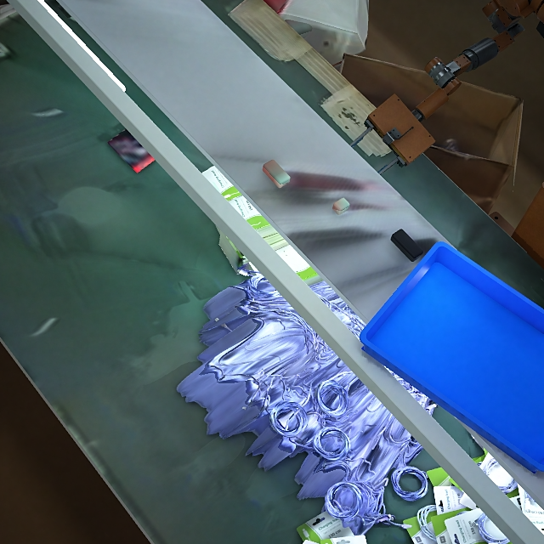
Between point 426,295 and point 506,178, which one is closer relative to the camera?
point 426,295

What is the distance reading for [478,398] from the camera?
6.751 ft

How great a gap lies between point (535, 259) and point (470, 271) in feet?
2.50

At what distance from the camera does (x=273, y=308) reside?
8.162ft

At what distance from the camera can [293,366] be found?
8.079 ft

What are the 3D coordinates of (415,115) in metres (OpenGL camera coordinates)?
(0.358, 0.392, -2.709)

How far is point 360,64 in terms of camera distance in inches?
137.61

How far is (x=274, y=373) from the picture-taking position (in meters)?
2.45

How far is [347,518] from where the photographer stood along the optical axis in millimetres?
2306

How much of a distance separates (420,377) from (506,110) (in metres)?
1.70

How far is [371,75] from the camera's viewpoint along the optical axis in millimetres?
3526

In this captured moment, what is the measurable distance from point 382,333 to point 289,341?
37.0 cm

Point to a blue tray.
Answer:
(429, 332)

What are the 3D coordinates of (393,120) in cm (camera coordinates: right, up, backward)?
(30.4, 37.8, -270.1)

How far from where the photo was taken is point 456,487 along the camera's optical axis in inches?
94.66

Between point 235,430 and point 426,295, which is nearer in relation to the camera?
point 426,295

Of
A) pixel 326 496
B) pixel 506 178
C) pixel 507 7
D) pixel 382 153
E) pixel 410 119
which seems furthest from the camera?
pixel 506 178

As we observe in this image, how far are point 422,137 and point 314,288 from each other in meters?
0.48
